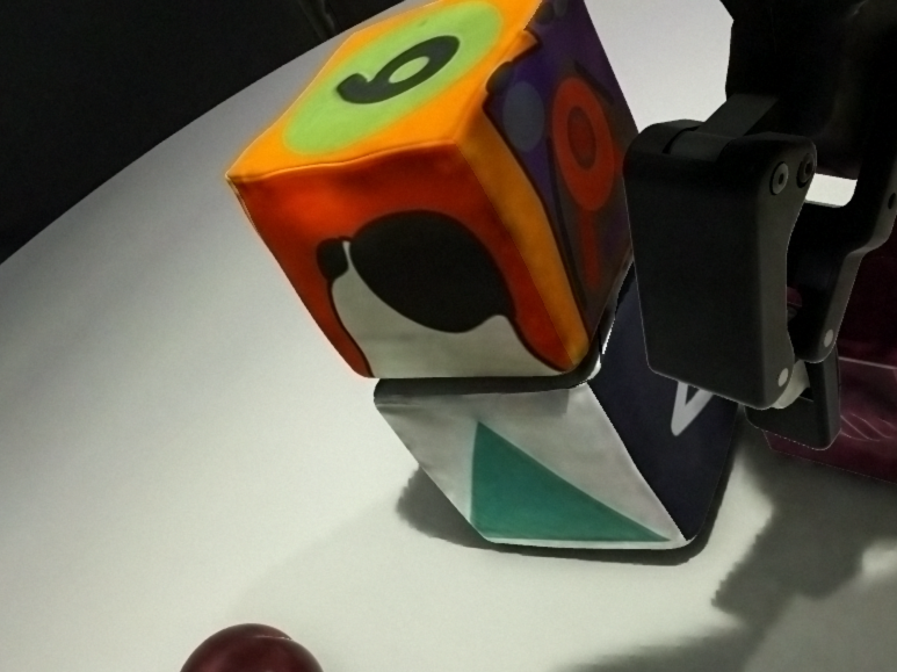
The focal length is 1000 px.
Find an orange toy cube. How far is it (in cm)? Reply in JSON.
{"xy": [453, 258], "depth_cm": 24.2}
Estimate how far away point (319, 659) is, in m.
0.348
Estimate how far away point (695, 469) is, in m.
0.290
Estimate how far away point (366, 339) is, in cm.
28.3
